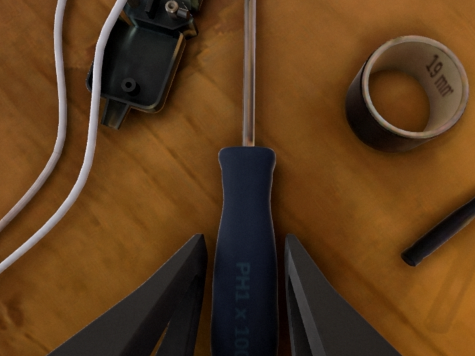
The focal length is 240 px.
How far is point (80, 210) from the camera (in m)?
0.11
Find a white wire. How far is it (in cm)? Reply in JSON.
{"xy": [58, 19], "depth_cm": 10.9}
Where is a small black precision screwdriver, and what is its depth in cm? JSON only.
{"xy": [441, 236], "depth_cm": 9.8}
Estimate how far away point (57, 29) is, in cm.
10.8
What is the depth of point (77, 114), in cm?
10.9
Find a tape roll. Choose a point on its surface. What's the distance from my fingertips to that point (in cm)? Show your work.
Where the fingertips would meet: at (245, 245), depth ≈ 9.6 cm
Tape roll: at (450, 79), depth ≈ 9.7 cm
Ahead = object depth − fingertip depth = 9.7 − 9.6 = 0.1 cm
Right of the fingertips ≈ 8.3 cm
Down from the fingertips ≈ -6.7 cm
Total distance = √(ahead² + right² + down²) = √(0.1² + 8.3² + (-6.7)²) = 10.7 cm
